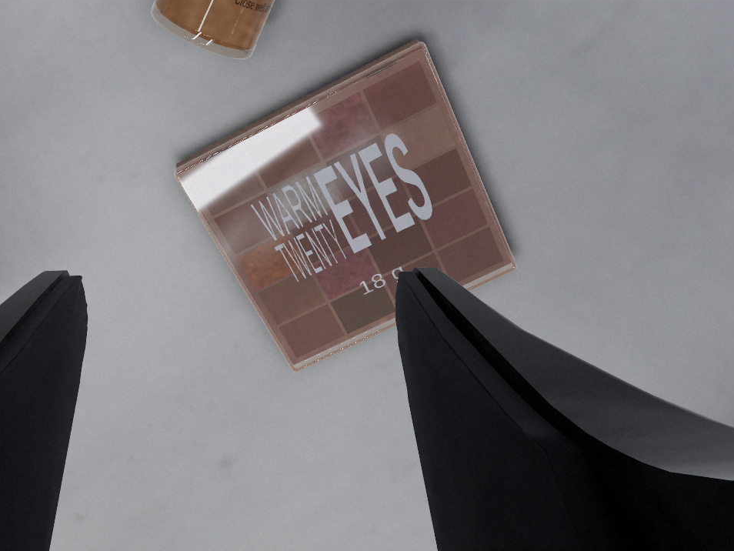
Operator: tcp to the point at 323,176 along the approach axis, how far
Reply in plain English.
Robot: Along where the gripper points, the separation between its tips and the point at 323,176 is 13.5 cm.
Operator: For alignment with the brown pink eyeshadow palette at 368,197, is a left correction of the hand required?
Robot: no
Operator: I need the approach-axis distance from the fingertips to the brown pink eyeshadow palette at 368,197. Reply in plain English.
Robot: The brown pink eyeshadow palette at 368,197 lies ahead of the gripper tips, along the gripper axis, by 13.1 cm.
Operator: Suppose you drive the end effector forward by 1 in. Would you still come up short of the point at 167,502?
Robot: yes
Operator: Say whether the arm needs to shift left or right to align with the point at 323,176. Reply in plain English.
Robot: In this image, the point at 323,176 sits on the gripper's right.
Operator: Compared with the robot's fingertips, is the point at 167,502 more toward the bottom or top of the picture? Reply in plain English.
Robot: The point at 167,502 is closer to the bottom edge than the robot's fingertips.
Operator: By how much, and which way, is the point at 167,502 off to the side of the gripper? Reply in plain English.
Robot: The off-center distance of the point at 167,502 from the gripper centerline is 3.9 cm left.
